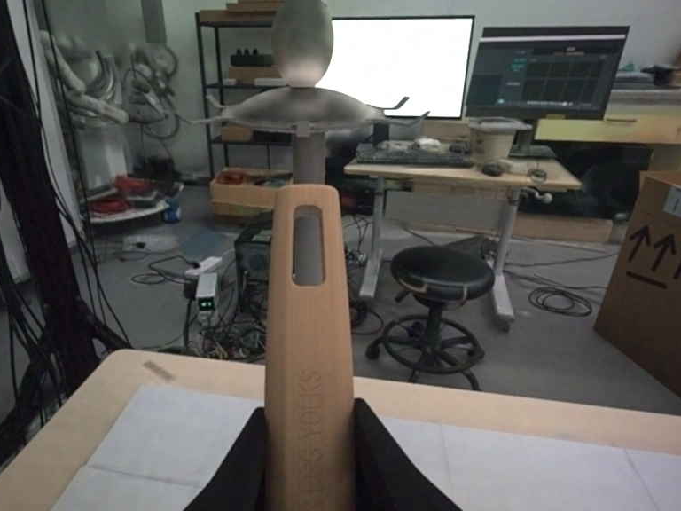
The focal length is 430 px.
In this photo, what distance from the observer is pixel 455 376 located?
1544 millimetres

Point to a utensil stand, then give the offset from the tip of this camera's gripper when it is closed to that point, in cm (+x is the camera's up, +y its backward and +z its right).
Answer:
(309, 47), offset (13.8, -7.7, -0.6)

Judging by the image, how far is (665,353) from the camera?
1552 mm

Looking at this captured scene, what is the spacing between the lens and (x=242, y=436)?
0.312 ft

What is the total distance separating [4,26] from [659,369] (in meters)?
2.185

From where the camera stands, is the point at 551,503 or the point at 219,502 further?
the point at 551,503

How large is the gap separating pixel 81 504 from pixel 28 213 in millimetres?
935

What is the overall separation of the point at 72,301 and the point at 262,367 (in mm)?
909

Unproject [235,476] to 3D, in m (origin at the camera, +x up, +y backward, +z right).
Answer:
(-0.042, -0.080, -0.020)

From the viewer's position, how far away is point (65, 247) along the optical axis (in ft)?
3.837

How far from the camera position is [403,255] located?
1.409 metres

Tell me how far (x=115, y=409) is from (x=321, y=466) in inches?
21.72

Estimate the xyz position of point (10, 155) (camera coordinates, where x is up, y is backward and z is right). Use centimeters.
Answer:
(25.0, -99.5, -82.8)

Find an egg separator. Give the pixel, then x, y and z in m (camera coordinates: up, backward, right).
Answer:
(310, 388), at (-0.032, -0.103, -0.008)

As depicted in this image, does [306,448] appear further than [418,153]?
No

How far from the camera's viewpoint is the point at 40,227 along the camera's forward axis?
108.5 centimetres

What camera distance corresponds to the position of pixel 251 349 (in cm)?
155.3

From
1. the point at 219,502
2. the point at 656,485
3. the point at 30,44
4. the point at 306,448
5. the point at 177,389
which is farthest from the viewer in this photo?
the point at 30,44

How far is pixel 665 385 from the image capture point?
1565mm
